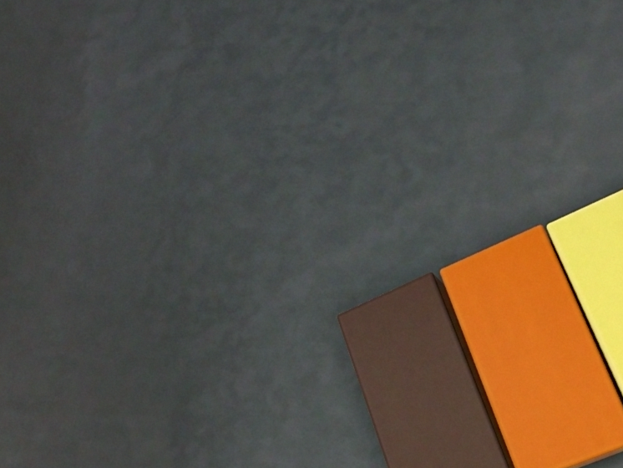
(1) How much jaw opening does the orange block @ [528, 368] require?
A: 0.077 m
B: 0.028 m
C: 0.047 m
D: 0.017 m
Solution: B
(2) Length of the orange block @ [528, 368] (longest side)?
A: 0.041 m
B: 0.058 m
C: 0.029 m
Solution: B
(3) What's the distance from my viewpoint to the orange block @ [528, 368]?
A: 0.312 m
B: 0.184 m
C: 0.528 m
Solution: B
